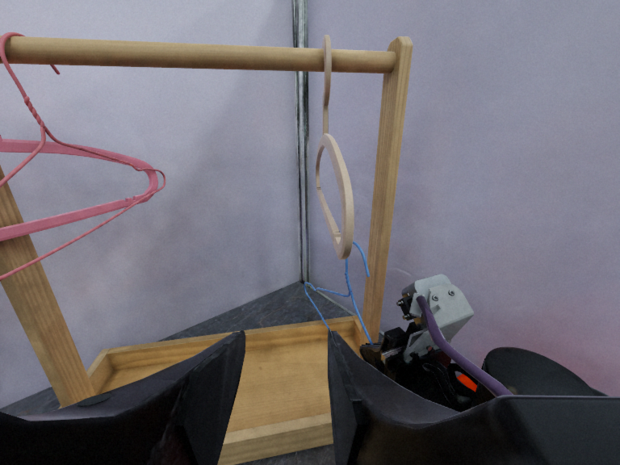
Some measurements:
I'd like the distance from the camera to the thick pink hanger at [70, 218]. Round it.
38 centimeters
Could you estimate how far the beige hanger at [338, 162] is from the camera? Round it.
22 centimeters
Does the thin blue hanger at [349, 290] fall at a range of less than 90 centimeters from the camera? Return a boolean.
True
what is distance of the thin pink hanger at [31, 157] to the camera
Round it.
28 centimeters
